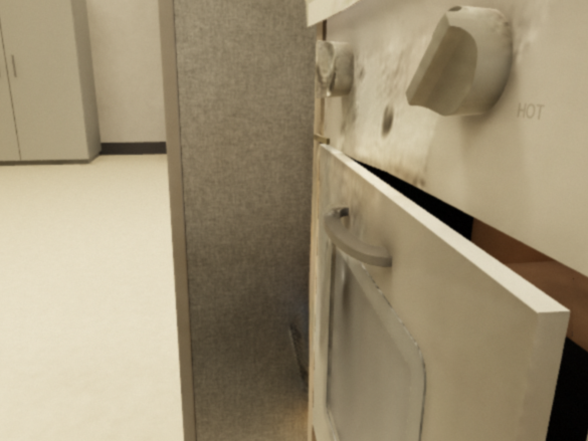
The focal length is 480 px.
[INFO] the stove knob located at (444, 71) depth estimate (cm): 17.8
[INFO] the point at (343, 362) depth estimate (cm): 37.5
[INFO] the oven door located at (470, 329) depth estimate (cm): 16.3
